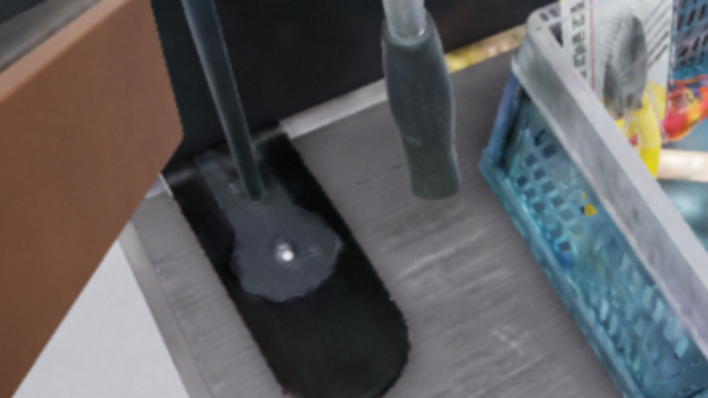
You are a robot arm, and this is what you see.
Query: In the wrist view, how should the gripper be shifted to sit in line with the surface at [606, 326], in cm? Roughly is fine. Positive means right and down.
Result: (10, 25)
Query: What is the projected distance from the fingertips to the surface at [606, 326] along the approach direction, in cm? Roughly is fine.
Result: 21
